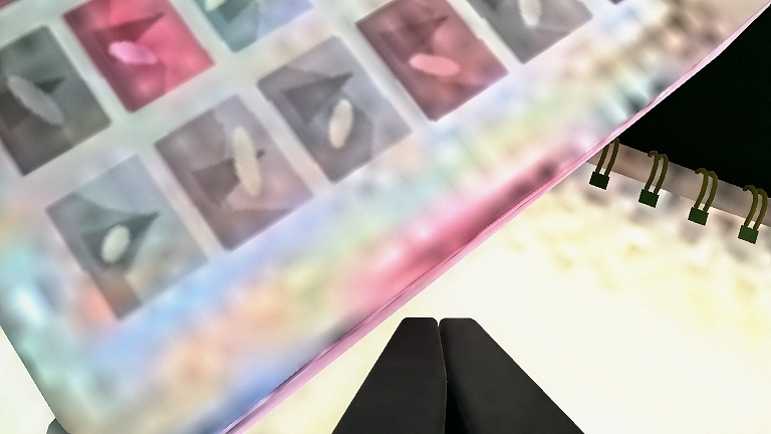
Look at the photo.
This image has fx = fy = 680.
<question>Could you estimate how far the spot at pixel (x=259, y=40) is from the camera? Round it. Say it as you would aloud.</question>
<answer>Three inches.</answer>
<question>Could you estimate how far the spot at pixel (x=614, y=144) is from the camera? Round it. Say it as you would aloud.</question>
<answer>Five inches.</answer>
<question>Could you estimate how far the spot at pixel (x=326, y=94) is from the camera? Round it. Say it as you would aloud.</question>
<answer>Three inches.</answer>
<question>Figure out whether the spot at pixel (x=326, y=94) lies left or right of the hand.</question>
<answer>Left.</answer>
